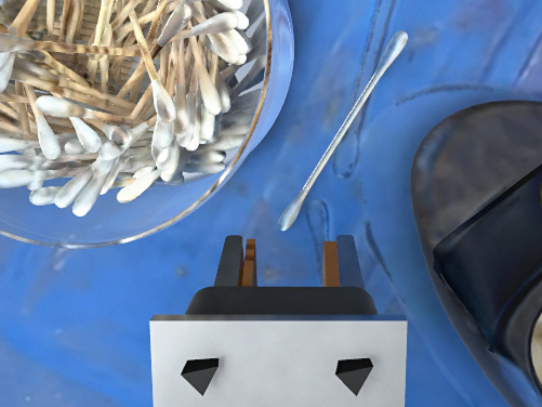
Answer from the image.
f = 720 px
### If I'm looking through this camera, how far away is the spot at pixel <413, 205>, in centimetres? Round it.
The depth of the spot at pixel <413, 205> is 20 centimetres.

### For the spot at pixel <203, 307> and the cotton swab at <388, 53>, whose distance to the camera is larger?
Out of the spot at pixel <203, 307> and the cotton swab at <388, 53>, the one further from the camera is the cotton swab at <388, 53>.

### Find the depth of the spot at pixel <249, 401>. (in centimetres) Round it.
Looking through the camera, the spot at pixel <249, 401> is about 8 centimetres away.

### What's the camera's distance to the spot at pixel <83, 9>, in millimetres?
The camera sees the spot at pixel <83, 9> at a depth of 202 millimetres.

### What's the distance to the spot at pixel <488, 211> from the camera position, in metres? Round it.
The distance from the camera to the spot at pixel <488, 211> is 0.18 metres.

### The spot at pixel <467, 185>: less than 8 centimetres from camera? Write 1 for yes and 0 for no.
0

